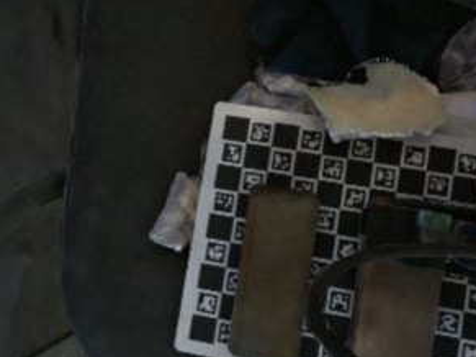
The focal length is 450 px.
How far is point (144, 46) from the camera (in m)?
0.414
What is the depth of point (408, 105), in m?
0.337
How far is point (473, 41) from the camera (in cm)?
38.7
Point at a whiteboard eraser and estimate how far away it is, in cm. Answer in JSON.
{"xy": [288, 226], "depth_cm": 33.0}
